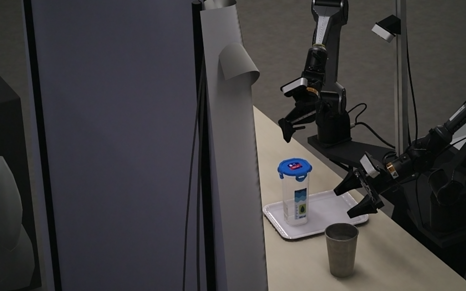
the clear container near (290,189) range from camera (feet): 14
